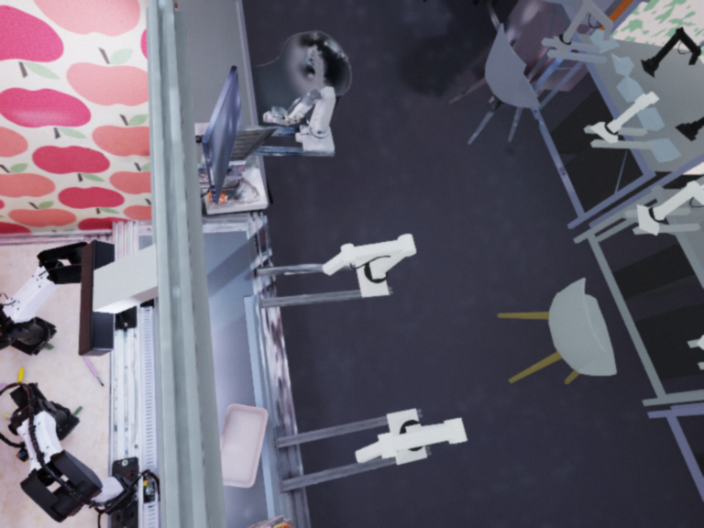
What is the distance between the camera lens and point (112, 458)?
1.245 m

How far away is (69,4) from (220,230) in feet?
2.994

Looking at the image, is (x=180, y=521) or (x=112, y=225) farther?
(x=112, y=225)

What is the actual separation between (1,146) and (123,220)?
0.484m

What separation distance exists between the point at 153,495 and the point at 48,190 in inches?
39.28

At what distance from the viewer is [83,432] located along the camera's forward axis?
1251 mm

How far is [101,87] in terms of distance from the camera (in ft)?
3.243

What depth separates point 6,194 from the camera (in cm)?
126.2

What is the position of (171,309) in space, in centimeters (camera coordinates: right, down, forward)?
(-22.8, 5.7, 51.7)

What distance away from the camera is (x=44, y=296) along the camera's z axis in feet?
3.457

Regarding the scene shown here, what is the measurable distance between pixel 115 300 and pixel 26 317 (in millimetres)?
757

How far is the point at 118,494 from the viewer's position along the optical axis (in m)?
1.062

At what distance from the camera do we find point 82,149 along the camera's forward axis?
3.794 ft

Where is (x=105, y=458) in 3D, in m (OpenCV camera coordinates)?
(-0.747, 0.591, 1.240)

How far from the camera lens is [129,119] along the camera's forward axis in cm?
109.8

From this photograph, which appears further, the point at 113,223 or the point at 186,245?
the point at 113,223

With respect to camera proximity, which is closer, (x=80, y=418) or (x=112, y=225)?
(x=80, y=418)
